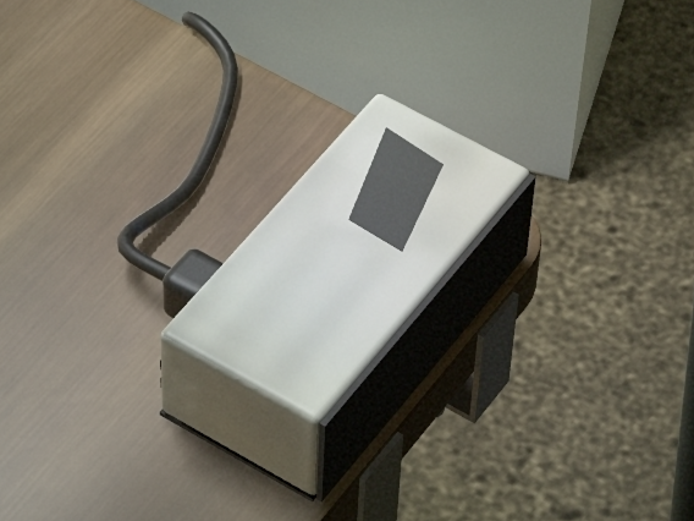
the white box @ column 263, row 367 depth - 1.1 m
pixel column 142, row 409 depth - 1.2 m
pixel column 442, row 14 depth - 2.3 m
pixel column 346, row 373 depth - 1.1 m
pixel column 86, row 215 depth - 1.2 m
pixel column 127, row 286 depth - 1.2 m
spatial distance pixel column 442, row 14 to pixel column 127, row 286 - 1.1 m
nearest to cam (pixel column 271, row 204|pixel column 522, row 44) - pixel column 271, row 204
